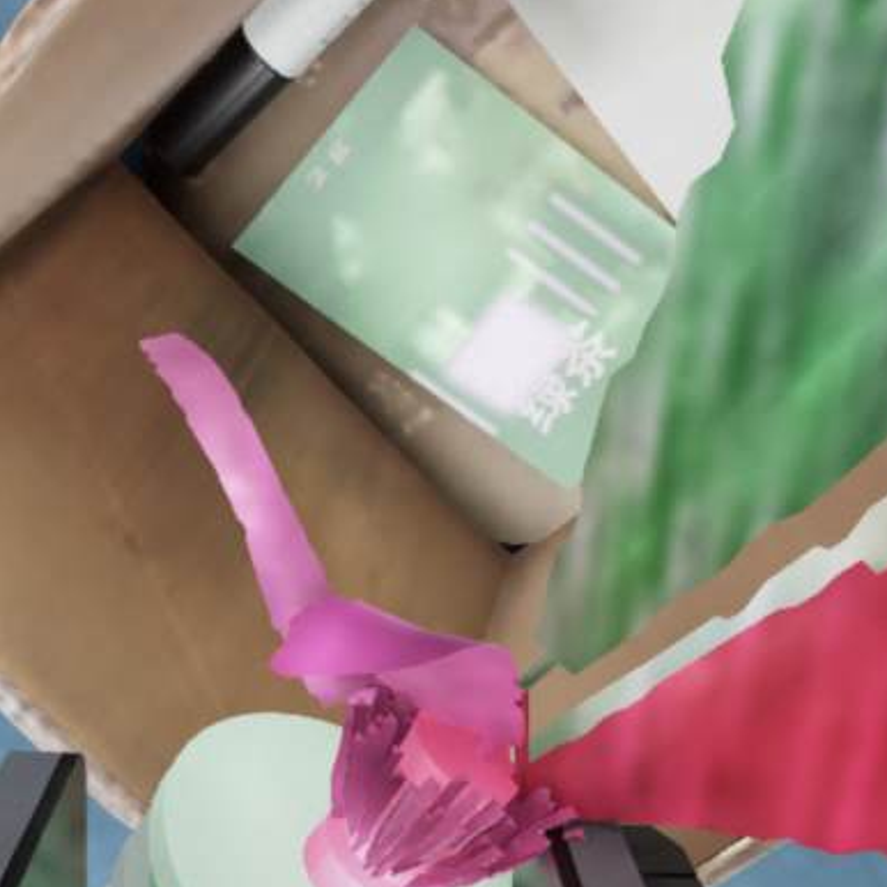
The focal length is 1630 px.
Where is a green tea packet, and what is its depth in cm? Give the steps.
Position in the image: (506, 318)
Edge pixels: (400, 369), (573, 149)
Apparent size = √((573 - 400)² + (369 - 149)²) = 280 px
Physical size ≈ 6.0 cm
Distance from the camera = focal length · physical size / apparent size = 1630 · 6.0 / 280 = 34.9 cm
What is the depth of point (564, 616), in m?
0.13
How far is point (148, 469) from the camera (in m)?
0.29
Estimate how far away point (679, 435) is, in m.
0.12
